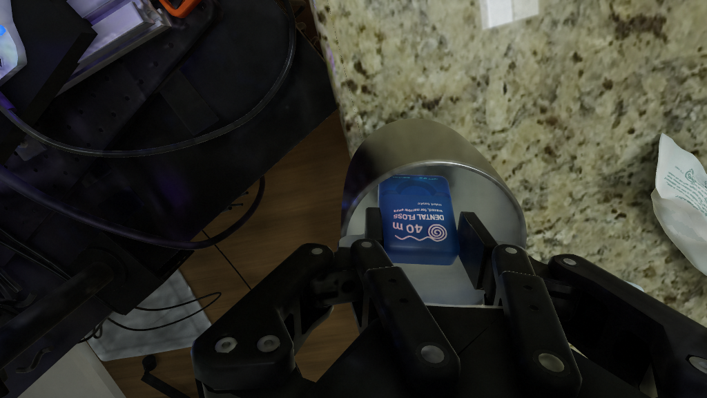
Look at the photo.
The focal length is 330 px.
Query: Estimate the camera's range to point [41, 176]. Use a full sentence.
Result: The distance between the lens and point [41, 176] is 38.2 centimetres.
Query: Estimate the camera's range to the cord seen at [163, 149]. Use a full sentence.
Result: The distance between the lens and the cord seen at [163, 149] is 31.7 centimetres.
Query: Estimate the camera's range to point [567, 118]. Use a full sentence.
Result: The distance between the lens and point [567, 118] is 22.2 centimetres.
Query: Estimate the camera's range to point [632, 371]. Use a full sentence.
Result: The distance between the lens and point [632, 371] is 9.7 centimetres.
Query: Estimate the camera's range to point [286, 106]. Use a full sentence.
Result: The distance between the lens and point [286, 106] is 34.5 centimetres.
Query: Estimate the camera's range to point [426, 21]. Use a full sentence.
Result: The distance between the lens and point [426, 21] is 20.6 centimetres.
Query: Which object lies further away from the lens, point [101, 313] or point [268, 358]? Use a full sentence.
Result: Given point [101, 313] and point [268, 358], the farther one from the lens is point [101, 313].
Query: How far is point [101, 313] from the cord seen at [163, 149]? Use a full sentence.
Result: The 3D distance between point [101, 313] and the cord seen at [163, 149] comes to 31.8 centimetres.
